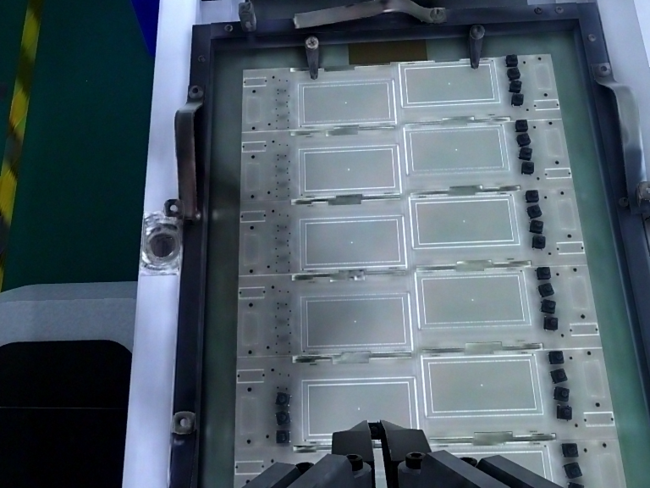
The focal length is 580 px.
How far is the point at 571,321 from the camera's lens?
0.979 feet

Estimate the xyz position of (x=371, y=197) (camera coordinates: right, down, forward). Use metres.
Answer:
(0.026, -0.026, 0.327)

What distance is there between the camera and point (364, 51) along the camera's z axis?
35.8 cm

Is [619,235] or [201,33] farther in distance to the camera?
[201,33]

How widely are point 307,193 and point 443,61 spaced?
11.9 centimetres

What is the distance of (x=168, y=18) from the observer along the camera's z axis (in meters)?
0.37

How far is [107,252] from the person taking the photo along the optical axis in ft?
3.63

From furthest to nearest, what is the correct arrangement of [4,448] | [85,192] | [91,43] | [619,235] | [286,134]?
[91,43]
[85,192]
[4,448]
[286,134]
[619,235]

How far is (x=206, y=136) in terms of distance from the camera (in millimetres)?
334

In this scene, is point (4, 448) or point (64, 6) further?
point (64, 6)

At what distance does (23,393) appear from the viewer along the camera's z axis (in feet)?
2.45

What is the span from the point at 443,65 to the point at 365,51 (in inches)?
1.93

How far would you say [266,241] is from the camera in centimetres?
32.0

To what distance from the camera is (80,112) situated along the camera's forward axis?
1208 mm

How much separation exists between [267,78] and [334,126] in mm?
53

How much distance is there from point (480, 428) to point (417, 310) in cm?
6.5

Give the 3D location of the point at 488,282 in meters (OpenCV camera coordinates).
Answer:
(0.087, 0.020, 0.307)
